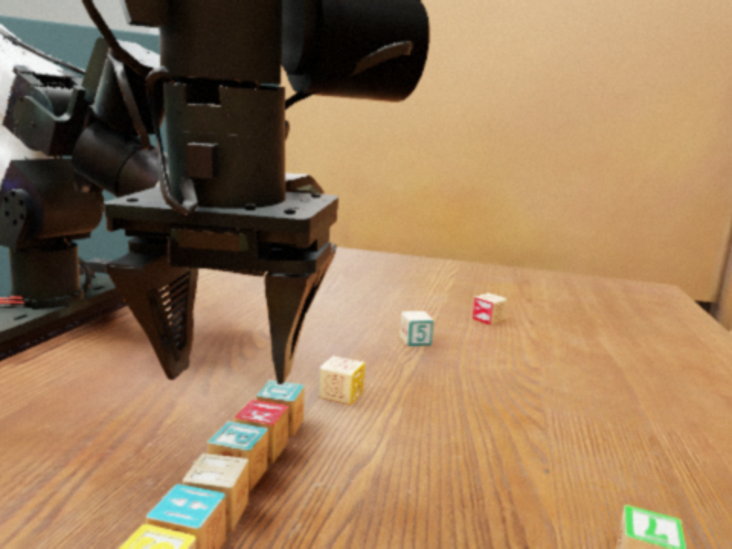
1. How far would I have to move to get from the point at (69, 185) to the cube at (264, 412) in a straight line, in millimetres? Digits only.
335
2. How far would I have to move to get from the point at (685, 206) to the point at (252, 162) in a straight line, in millimetres? Digits only.
932
3. How far into the scene is the cube at (264, 412), counting from the camera, in millimetres? Digits only.
410
4. Estimate depth: the point at (69, 185). (in millimetres) Digits only.
579
5. How far is the point at (252, 162) from me, looking through this camera, in millimetres? Digits only.
269
